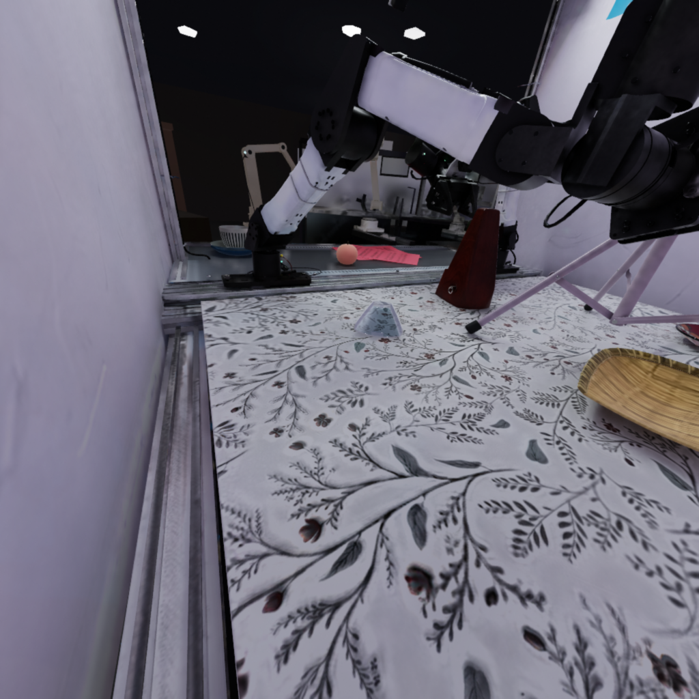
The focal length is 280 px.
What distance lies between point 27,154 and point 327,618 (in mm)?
340

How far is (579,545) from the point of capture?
19.3 centimetres

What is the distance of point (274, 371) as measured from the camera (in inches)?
13.73

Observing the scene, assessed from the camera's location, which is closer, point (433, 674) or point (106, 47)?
point (433, 674)

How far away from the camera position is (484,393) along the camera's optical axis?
0.34m

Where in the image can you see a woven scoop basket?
(672, 389)

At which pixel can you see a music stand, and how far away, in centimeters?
(652, 257), 41.4 centimeters

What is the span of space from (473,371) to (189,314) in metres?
0.51

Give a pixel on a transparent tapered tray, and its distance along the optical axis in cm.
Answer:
[375, 319], 50.9 cm

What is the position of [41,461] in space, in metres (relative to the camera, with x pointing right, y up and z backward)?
(-0.170, -0.062, -0.153)

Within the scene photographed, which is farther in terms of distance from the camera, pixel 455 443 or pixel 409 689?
pixel 455 443

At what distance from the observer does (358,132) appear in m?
0.38

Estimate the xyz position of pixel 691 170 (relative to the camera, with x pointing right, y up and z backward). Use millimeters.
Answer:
(308, 161, -249)

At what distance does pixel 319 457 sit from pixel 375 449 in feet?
0.17

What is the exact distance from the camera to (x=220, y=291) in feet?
1.94

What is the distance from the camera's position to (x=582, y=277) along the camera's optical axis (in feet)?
3.08

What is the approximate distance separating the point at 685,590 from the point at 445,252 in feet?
4.23

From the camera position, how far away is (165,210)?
694 mm

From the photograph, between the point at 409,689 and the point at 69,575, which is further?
the point at 69,575

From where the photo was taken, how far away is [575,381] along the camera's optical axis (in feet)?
1.26
